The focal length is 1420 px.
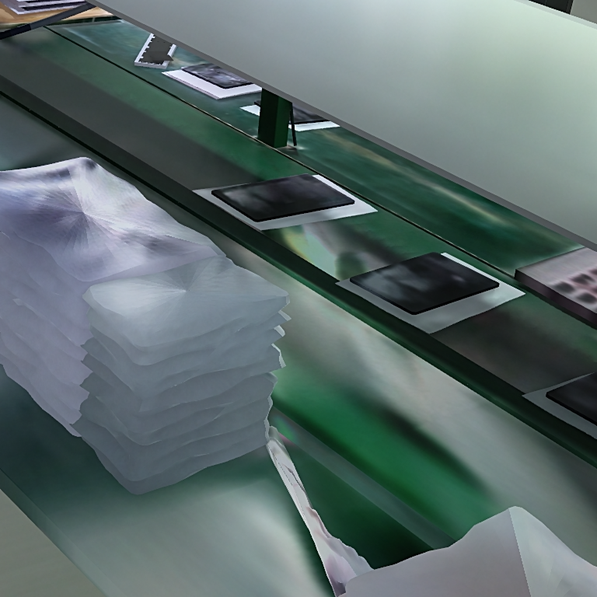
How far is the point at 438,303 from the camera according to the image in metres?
2.326

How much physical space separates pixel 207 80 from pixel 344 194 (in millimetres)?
680

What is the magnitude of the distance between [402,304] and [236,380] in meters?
0.585

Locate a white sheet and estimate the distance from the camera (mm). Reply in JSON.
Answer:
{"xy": [495, 297], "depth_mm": 2392}

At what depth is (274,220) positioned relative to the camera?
2.603 m

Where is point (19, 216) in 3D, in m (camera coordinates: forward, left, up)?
(1.915, 0.377, 0.111)

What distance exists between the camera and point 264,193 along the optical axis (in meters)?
2.700

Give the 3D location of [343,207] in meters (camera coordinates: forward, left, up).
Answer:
(2.692, -0.085, 0.173)

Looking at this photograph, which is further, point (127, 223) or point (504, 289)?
point (504, 289)

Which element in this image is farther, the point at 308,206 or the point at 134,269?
the point at 308,206

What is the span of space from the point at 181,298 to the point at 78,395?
0.666 feet

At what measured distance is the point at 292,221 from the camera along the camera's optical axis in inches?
102.70

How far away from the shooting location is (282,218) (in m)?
2.618

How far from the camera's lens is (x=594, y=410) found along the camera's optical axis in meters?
2.051

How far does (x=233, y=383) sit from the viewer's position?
177.9 cm

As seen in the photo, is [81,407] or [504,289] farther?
[504,289]

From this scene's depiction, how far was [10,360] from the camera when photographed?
6.448 ft

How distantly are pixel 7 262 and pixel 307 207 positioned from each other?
2.822ft

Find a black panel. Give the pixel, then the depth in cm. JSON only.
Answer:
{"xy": [441, 287], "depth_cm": 238.8}
